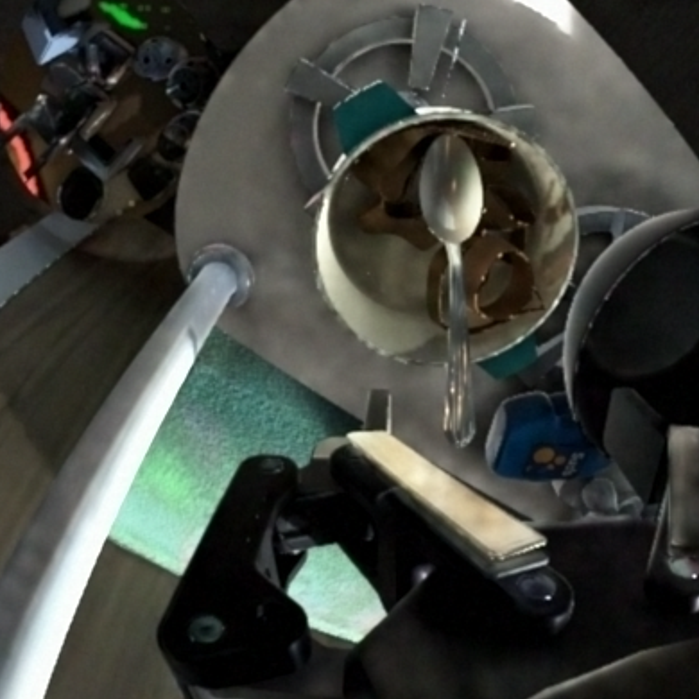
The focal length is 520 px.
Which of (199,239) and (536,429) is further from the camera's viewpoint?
(536,429)

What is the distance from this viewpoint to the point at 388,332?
27.2 cm

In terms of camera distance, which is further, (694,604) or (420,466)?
(420,466)

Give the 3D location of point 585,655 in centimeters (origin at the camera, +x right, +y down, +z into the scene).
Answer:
(3.2, 4.5, 6.1)

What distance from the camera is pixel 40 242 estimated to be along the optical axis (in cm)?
91.9

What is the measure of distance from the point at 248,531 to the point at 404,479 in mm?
31

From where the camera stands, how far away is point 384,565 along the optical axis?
0.101 metres

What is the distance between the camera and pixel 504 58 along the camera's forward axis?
0.257m

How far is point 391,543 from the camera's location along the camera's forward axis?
95 mm

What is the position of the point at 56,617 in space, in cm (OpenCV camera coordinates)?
(-8.1, 7.2, 11.5)

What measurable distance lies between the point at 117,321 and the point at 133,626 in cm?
55.9

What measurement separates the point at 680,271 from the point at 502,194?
13.8 cm

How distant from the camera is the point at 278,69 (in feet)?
0.870

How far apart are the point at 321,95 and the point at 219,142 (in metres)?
0.074

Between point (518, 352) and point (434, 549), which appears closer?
point (434, 549)

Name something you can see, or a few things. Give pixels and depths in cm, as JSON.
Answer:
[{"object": "brown curled strip", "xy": [409, 140], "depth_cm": 23.0}, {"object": "spoon", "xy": [448, 208], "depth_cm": 24.2}]

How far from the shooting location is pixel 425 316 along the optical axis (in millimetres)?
298

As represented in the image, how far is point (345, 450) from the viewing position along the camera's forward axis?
118 millimetres
